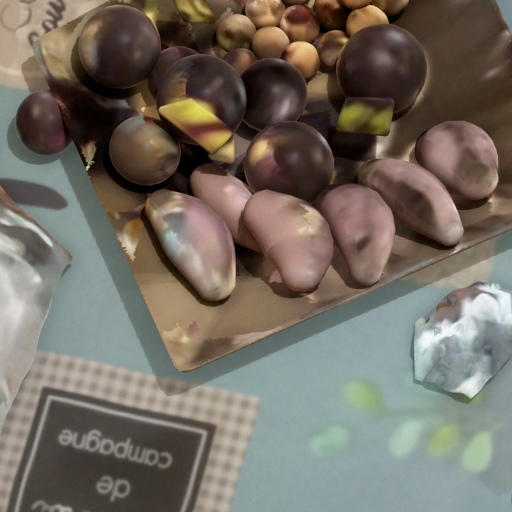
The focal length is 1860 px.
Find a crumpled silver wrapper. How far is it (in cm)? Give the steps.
Location: (468, 322)
Edges: (463, 288), (463, 393)
Apparent span = 393 − 288 = 105 px
True span ≈ 6.7 cm
Depth = focal length × true span / apparent span = 1860 × 6.7 / 105 = 118.7 cm
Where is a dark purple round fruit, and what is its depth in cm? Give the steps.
Location: (47, 123)
Edges: (28, 95), (52, 155)
Apparent span = √((52 − 28)² + (155 − 95)²) = 65 px
True span ≈ 4.4 cm
Depth = focal length × true span / apparent span = 1860 × 4.4 / 65 = 125.9 cm
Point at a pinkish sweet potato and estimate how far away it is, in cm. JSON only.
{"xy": [468, 159], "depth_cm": 116.5}
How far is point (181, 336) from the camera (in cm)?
118.4
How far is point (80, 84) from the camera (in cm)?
126.8
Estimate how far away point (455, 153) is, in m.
1.17
